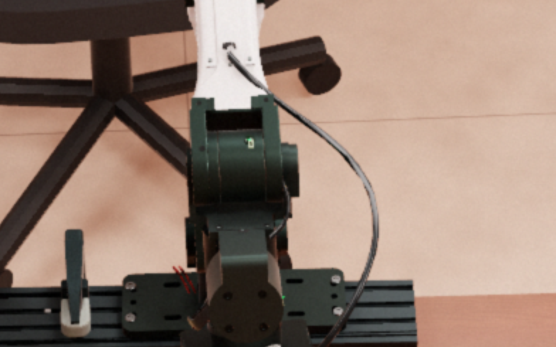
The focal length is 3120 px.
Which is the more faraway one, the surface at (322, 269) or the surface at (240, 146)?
The surface at (322, 269) is deeper.
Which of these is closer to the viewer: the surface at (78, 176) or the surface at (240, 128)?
The surface at (240, 128) is closer.
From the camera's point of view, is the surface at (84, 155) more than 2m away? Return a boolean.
True
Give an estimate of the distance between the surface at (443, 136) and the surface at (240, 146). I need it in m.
Around 1.9m.
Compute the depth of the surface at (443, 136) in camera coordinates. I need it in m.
It's 4.3m away.
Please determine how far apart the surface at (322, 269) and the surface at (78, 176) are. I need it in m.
I'd say 1.5m.
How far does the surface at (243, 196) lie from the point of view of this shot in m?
2.4m, roughly.
